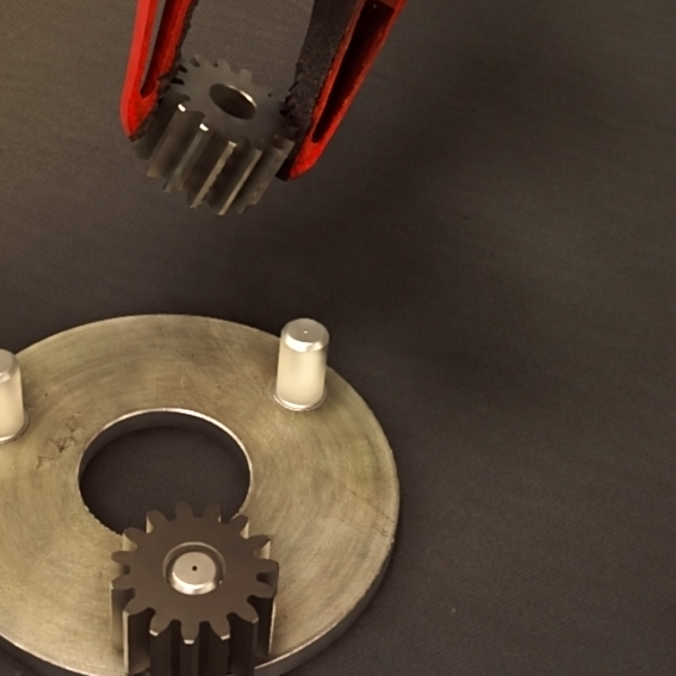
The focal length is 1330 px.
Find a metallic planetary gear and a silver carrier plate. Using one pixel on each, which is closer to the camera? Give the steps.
Metallic planetary gear: at (205, 637), depth ≈ 32.2 cm
Silver carrier plate: at (29, 433), depth ≈ 39.8 cm
Comparison: 32.2 < 39.8
Closer to the camera: metallic planetary gear
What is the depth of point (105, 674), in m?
0.336
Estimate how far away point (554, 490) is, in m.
0.398
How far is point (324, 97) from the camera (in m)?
0.383
